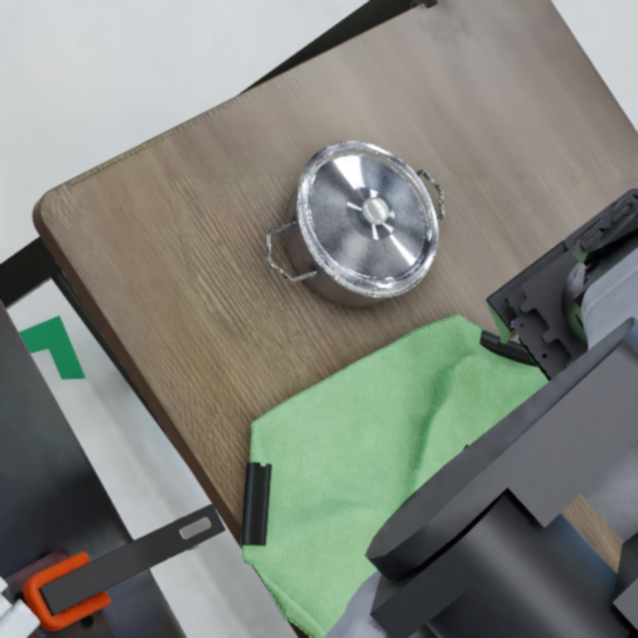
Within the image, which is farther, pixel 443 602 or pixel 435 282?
pixel 435 282

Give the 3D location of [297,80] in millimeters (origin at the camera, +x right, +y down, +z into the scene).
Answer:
(-14, -152, 1337)

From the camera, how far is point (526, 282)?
110.8 cm

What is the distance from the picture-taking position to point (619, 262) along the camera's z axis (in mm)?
916

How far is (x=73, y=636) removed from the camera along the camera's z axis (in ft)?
3.425

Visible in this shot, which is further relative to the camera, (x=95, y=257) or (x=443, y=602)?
(x=95, y=257)

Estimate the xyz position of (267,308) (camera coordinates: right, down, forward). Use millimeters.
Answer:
(-31, -6, 1264)

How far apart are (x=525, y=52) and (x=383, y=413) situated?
313 millimetres

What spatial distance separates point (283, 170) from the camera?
1.306 m

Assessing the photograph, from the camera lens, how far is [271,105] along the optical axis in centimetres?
132.0

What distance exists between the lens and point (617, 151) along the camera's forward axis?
145.3cm

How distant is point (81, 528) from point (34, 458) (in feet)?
0.143

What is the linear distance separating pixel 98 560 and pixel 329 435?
245 millimetres

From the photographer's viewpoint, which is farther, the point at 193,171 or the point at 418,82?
the point at 418,82

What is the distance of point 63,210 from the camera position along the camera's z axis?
121.8 cm

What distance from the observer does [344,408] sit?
125.4 centimetres

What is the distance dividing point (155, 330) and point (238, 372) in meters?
0.057

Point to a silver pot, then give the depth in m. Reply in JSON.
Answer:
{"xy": [302, 256], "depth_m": 1.269}
